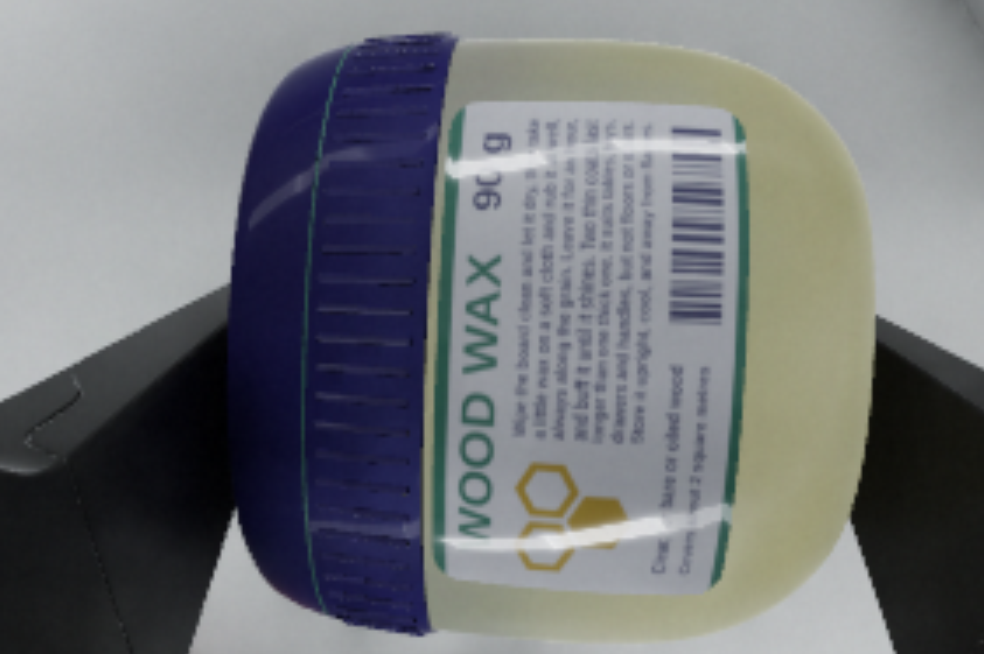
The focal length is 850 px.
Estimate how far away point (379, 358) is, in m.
0.083
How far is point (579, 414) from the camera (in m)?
0.079
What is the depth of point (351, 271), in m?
0.083
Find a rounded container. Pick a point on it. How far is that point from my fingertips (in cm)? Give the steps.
Where the fingertips would meet: pixel (536, 326), depth ≈ 11.0 cm
Rounded container: pixel (516, 365), depth ≈ 8.0 cm
Ahead = object depth − fingertip depth = 8.0 − 11.0 = -3.0 cm
Right of the fingertips ≈ -0.4 cm
Down from the fingertips ≈ 0.3 cm
Total distance = √(ahead² + right² + down²) = √((-3.0)² + (-0.4)² + 0.3²) = 3.0 cm
